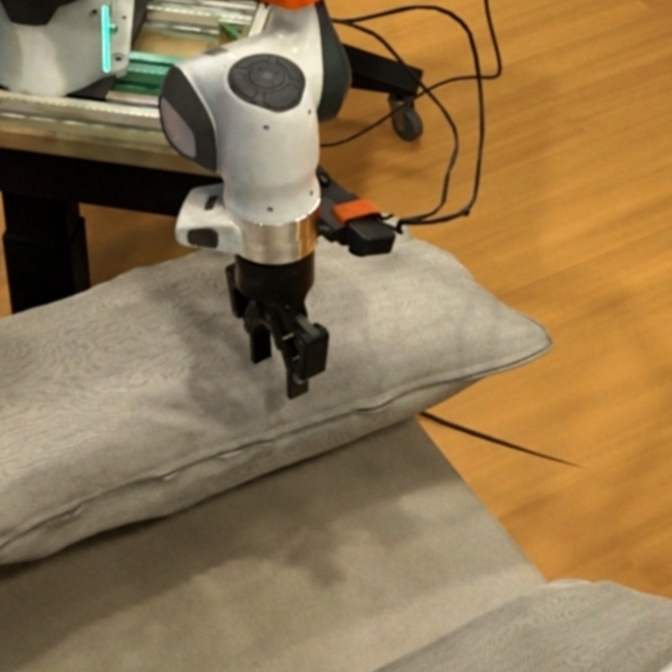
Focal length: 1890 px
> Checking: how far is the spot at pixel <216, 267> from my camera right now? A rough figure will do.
2.0 m
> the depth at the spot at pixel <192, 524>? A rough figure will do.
2.1 m
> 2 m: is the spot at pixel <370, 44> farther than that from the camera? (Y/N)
Y
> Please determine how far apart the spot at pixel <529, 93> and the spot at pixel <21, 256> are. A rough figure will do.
1.4 m
